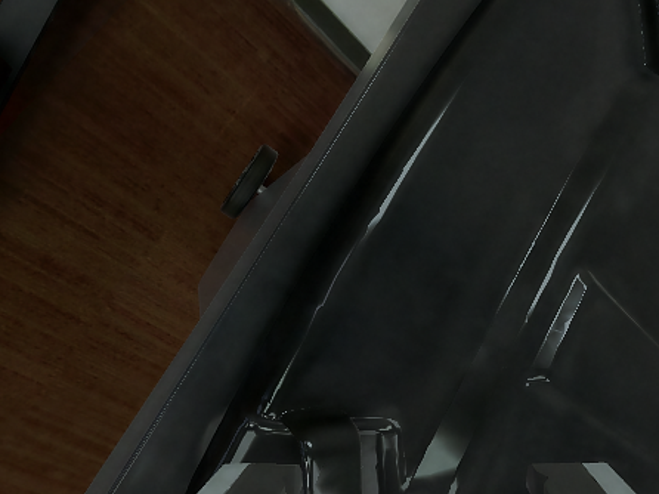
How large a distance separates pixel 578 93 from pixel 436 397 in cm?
16.1

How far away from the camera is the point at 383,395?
0.564 ft

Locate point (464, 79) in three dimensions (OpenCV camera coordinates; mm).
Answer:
(61, -71, 190)

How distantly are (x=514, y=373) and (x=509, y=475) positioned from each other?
47 mm

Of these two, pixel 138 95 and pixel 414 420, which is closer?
pixel 414 420

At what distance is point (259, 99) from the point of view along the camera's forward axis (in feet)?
3.923

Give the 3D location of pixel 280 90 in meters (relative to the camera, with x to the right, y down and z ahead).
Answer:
(-0.109, -0.389, 1.211)

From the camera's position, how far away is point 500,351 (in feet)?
0.581

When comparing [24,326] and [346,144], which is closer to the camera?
[346,144]

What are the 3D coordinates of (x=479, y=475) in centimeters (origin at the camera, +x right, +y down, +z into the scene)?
(6.5, 9.9, 16.6)

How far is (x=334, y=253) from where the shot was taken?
17.9cm

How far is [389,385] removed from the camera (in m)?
0.173

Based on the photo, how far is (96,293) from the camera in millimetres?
1088

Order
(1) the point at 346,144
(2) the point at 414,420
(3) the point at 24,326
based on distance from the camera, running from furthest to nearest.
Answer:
(3) the point at 24,326
(1) the point at 346,144
(2) the point at 414,420

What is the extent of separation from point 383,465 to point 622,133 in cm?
19.3

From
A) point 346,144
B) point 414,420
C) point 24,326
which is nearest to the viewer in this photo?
point 414,420

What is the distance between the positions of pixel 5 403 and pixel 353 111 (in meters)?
1.160

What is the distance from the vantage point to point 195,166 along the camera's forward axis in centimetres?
115.1

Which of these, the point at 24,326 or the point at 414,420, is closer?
the point at 414,420

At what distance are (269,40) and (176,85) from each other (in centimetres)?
25.8

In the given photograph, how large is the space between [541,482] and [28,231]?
46.84 inches

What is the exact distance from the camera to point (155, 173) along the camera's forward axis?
1.127 m

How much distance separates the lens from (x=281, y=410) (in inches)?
6.43
